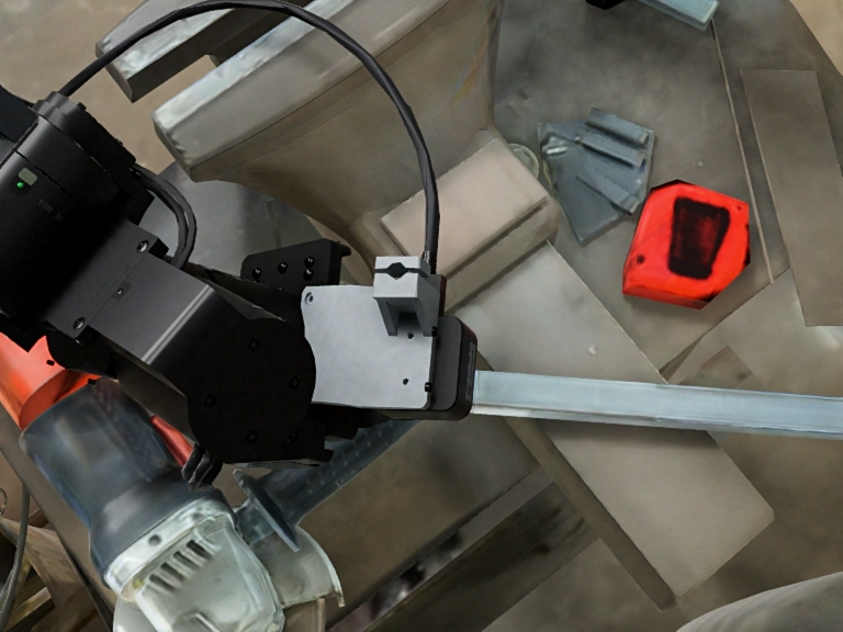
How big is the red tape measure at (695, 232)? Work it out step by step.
Real span ≈ 7.0 cm
Edge pixels: (674, 304), (709, 189)
Span in the image = √((709 − 674)² + (304 − 189)²) = 120 px
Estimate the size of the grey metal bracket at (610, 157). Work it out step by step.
Real span ≈ 7.2 cm
Edge pixels: (549, 188), (654, 136)
Span in the image = √((654 − 549)² + (188 − 136)²) = 117 px
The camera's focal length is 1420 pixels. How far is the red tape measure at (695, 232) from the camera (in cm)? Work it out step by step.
Distance = focal length × real span ÷ span in the image = 1420 × 7.0 ÷ 120 = 82.8 cm
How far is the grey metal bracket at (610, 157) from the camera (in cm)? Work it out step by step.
Distance = focal length × real span ÷ span in the image = 1420 × 7.2 ÷ 117 = 87.4 cm
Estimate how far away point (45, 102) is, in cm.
54.5
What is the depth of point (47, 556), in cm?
131.7
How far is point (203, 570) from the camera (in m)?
0.71
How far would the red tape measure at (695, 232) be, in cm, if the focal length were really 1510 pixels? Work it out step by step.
Distance = focal length × real span ÷ span in the image = 1510 × 7.0 ÷ 120 = 88.1 cm
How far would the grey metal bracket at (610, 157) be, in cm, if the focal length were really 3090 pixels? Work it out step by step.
Distance = focal length × real span ÷ span in the image = 3090 × 7.2 ÷ 117 = 190.2 cm
